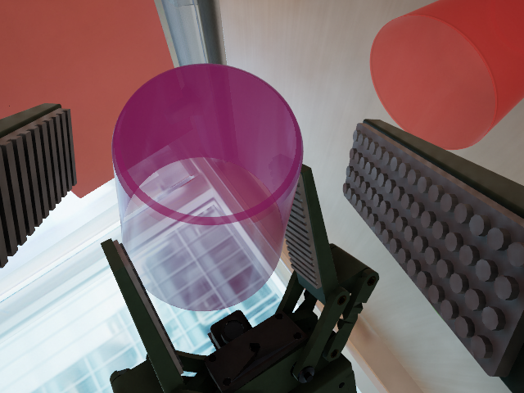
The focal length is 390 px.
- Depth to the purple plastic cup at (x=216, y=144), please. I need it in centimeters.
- approximately 11.1 cm
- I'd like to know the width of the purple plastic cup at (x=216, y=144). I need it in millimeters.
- approximately 53 mm
